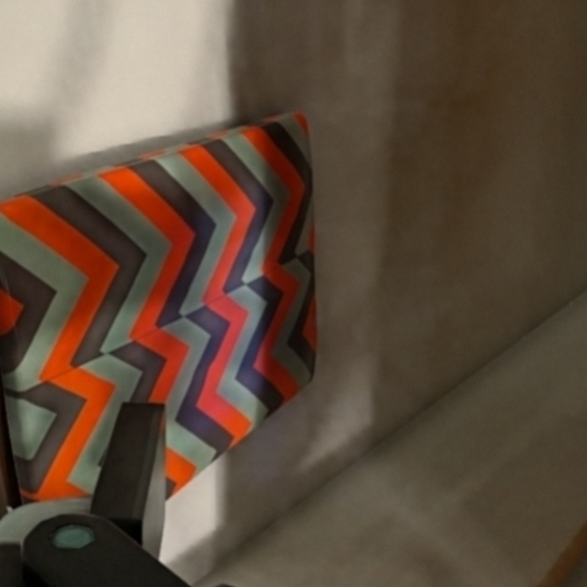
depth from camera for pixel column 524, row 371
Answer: Approx. 40.4 centimetres.
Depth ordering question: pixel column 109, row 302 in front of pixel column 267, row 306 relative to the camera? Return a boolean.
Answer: True
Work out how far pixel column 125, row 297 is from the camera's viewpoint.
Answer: Approx. 19.0 centimetres.
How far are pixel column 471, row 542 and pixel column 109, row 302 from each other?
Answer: Approx. 14.3 centimetres.
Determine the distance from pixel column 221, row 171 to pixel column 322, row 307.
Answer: Approx. 8.1 centimetres.
